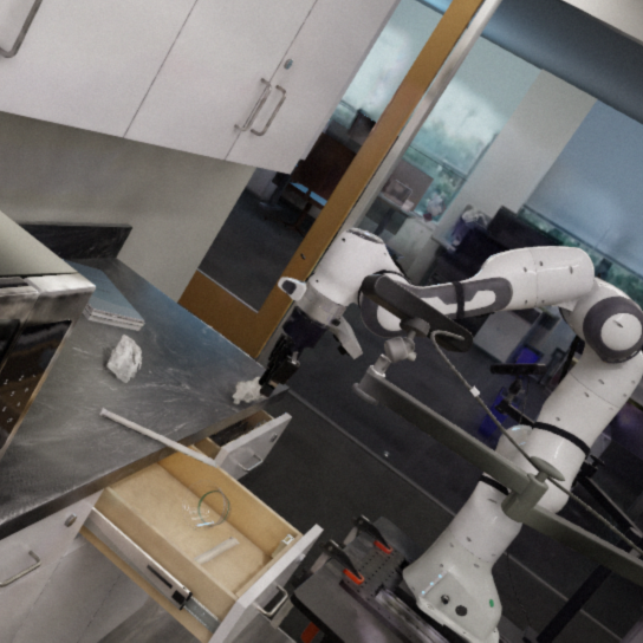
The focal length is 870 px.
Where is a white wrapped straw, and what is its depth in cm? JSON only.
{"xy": [151, 435], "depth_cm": 157.7}
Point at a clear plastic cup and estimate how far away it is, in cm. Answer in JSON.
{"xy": [196, 500], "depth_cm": 173.9}
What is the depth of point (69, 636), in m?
1.90
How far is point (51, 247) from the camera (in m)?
2.08
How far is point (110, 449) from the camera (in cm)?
147.2
